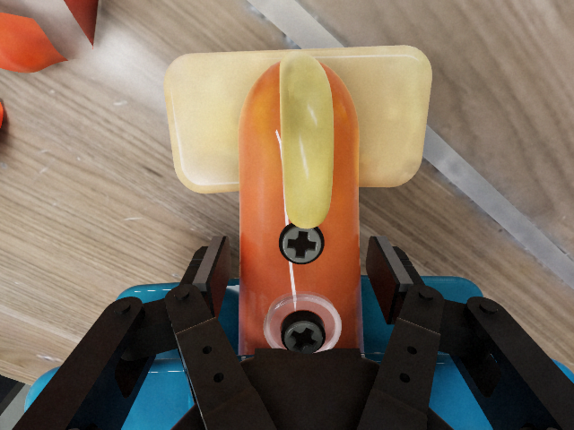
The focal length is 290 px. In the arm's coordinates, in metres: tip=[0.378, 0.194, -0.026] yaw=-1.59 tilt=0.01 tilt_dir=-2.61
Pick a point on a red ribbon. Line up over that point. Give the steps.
Red ribbon: pixel (28, 55)
Spot straight below the gripper: (297, 231)
Offset right in the image ≈ -0.148 m
Offset up in the image ≈ 0.088 m
Image right, in the arm's axes = (cos(yaw), sin(yaw)) = (cos(-1.59), sin(-1.59)) = (-0.019, -1.000)
Image up, in the arm's axes = (-sin(yaw), cos(yaw)) = (1.000, -0.019)
Move = offset right · image right + offset up · image up = -0.148 · (-0.019, -1.000) + 0.088 · (1.000, -0.019) = (0.091, 0.146) m
New position = tip + move = (0.378, 0.194) + (0.091, 0.146) = (0.469, 0.340) m
Length of the move = √(0.091² + 0.146²) = 0.172 m
Already lined up (within 0.02 m)? 0.172 ≥ 0.02, so no
